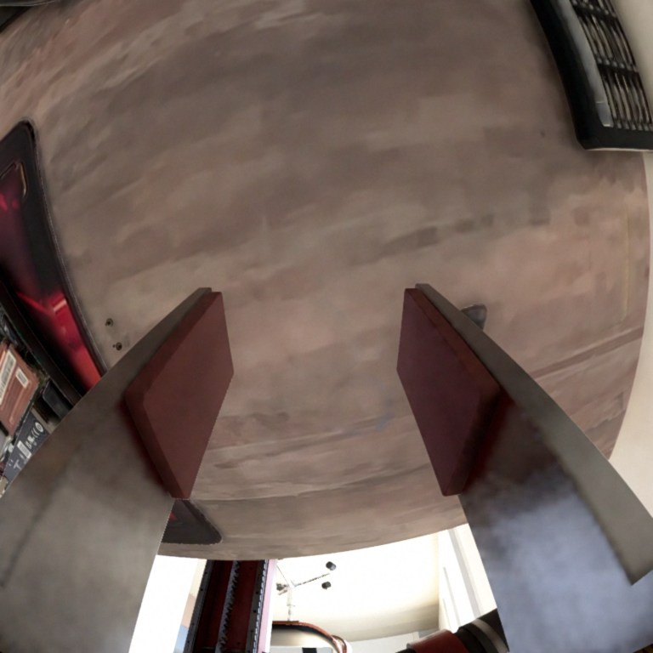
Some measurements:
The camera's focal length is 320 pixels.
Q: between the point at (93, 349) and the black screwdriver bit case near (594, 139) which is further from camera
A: the point at (93, 349)
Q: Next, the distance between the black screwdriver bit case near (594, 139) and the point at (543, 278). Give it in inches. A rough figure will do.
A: about 3 in
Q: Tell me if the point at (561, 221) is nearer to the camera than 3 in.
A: nope
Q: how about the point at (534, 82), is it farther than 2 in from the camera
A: yep
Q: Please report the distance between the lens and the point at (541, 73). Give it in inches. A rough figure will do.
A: about 4 in
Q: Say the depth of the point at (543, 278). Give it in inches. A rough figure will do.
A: about 5 in
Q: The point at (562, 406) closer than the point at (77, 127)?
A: nope
